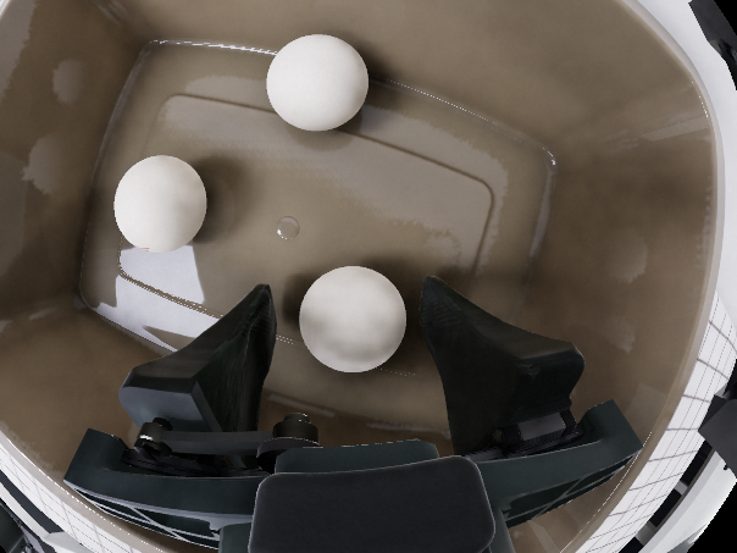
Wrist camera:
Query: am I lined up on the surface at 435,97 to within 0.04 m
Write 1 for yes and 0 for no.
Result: 0
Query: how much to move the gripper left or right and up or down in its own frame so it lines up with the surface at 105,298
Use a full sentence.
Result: The alignment correction needed for the surface at 105,298 in the gripper frame is 0.135 m left and 0.010 m down.
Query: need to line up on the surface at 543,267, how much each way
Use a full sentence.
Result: Centering the claw on the surface at 543,267 means moving it 0.095 m right and 0.008 m up.
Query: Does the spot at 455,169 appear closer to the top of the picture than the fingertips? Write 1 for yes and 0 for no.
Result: 1.
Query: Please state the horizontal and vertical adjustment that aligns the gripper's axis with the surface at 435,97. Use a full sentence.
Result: To center the surface at 435,97 on the tool axis, the gripper moves 0.042 m right and 0.081 m up.
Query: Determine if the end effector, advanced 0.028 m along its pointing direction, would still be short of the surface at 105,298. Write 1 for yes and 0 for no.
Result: 0
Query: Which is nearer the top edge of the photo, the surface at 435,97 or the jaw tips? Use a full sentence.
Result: The surface at 435,97 is closer to the top edge than the jaw tips.
